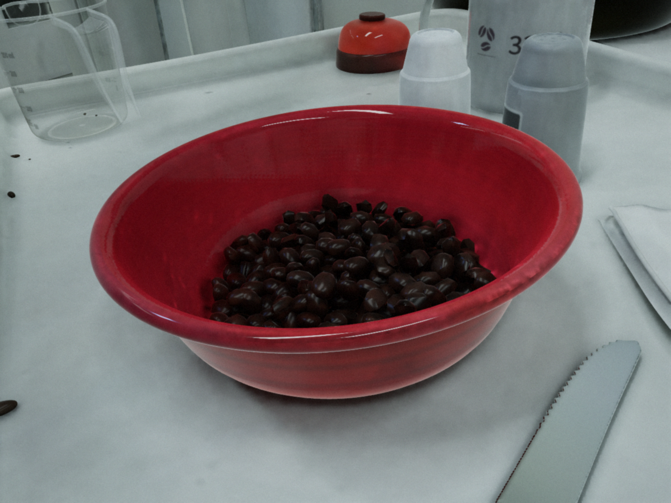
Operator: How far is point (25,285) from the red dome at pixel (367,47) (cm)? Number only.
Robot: 34.1
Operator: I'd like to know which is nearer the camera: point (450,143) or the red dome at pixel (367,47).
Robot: point (450,143)
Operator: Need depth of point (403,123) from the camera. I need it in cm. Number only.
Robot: 25.3
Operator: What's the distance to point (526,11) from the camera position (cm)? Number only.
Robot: 34.8
